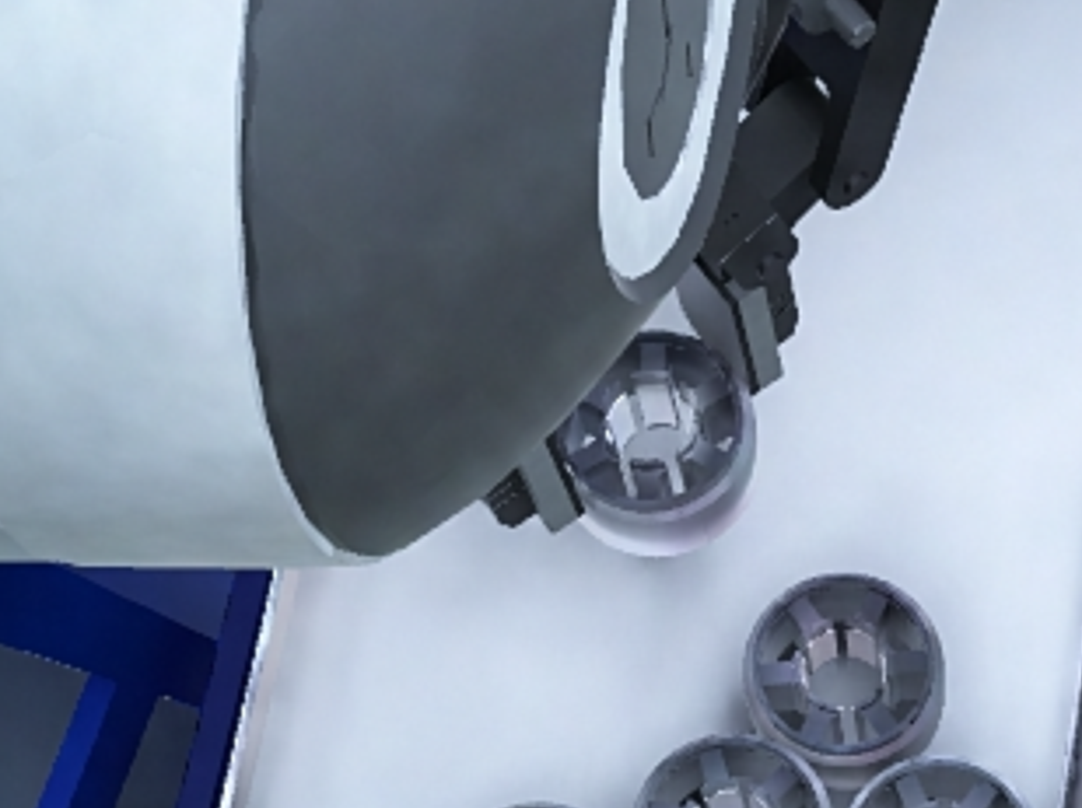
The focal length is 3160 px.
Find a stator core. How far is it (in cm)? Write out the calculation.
Pixel: (656, 529)
Edges: (595, 535), (734, 371)
Size in pixels = √((734 - 595)² + (535 - 371)²) = 215 px
Real size ≈ 3.8 cm
Depth = focal length · real size / size in pixels = 3160 · 3.8 / 215 = 55.9 cm
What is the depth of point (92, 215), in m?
0.223
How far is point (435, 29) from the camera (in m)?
0.225
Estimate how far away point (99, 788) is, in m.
1.302
